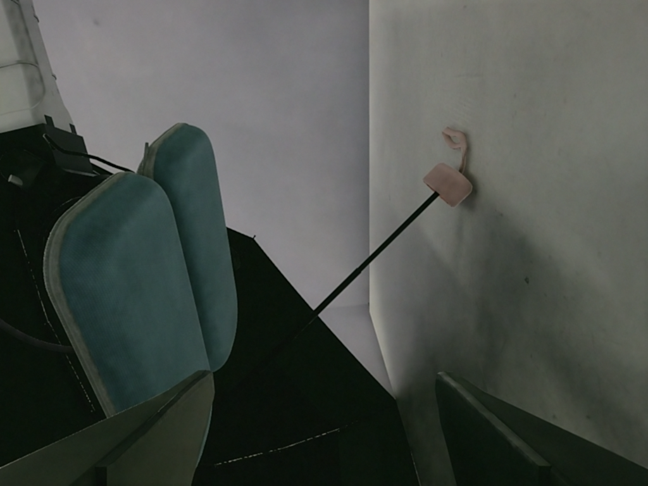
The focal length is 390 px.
In terms of distance from the camera, does the spot at pixel 437,45 exceed the spot at pixel 272,66? (Y/N) Answer: N.
which one is more distant the spot at pixel 602,415 or the spot at pixel 247,413 Answer: spot at pixel 247,413
depth check: the spot at pixel 201,228 vs the spot at pixel 443,125, which is farther Answer: spot at pixel 443,125
Give the 3D distance separating the spot at pixel 272,66 and the spot at pixel 602,415. (Unit: m) Leave out the unit. Answer: 0.738
I want to know how far the spot at pixel 437,45 is from the spot at pixel 443,125. (Unit: m) Leave out the unit. Answer: 0.078
